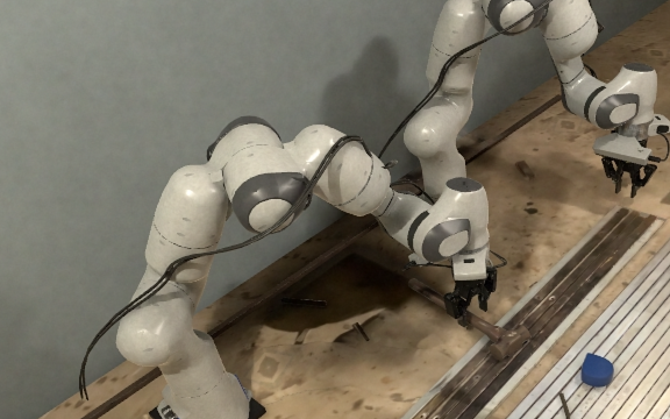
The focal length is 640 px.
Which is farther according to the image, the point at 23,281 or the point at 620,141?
the point at 620,141

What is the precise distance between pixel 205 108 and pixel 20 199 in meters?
0.443

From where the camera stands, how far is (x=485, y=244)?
126.6 cm

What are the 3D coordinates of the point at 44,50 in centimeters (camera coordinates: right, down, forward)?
(-54.3, -29.5, 123.5)

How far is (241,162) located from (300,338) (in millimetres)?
668

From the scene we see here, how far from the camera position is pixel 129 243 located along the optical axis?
1468 mm

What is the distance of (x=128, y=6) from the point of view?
1.315 meters

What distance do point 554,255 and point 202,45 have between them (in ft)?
3.231

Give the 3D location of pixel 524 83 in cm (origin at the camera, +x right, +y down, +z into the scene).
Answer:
(69.1, -45.6, 234.8)

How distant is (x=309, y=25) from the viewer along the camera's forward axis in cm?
162.7

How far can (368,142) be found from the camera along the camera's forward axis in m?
1.893

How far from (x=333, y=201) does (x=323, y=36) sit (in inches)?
29.88

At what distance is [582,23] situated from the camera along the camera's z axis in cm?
135.5

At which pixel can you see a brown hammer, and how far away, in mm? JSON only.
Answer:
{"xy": [510, 341], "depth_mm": 1324}

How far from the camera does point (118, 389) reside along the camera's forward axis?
147.3 cm

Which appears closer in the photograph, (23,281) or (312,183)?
(312,183)

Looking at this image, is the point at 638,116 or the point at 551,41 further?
the point at 638,116

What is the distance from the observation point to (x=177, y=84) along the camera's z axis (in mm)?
1434
